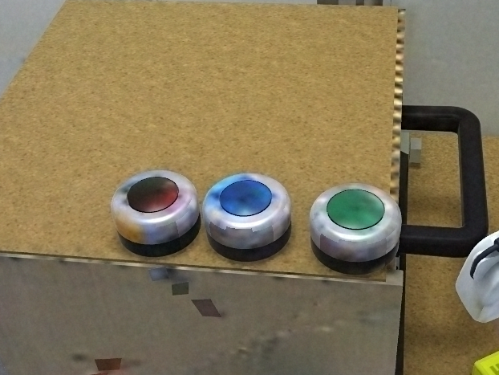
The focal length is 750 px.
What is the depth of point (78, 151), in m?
0.718
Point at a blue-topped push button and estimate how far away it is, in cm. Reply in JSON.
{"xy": [243, 235], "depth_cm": 57.7}
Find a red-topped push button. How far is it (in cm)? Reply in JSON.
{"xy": [173, 227], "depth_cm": 59.1}
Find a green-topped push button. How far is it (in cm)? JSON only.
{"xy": [342, 246], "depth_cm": 56.1}
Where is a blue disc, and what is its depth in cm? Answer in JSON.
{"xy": [232, 197], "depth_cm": 59.6}
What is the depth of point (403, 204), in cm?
106.9
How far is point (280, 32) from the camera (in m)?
0.851
